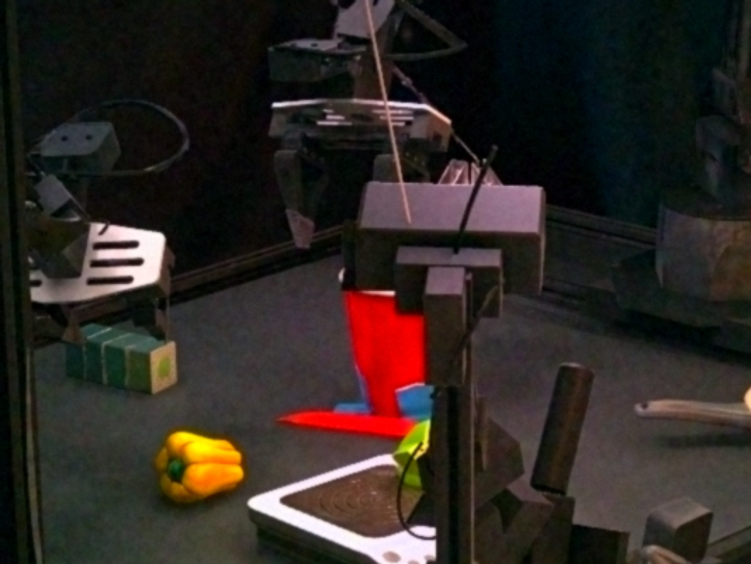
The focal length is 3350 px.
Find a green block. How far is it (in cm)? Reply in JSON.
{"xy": [116, 373], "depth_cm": 276.8}
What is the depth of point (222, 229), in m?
3.049
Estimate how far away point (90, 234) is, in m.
2.494
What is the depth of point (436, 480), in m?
1.809
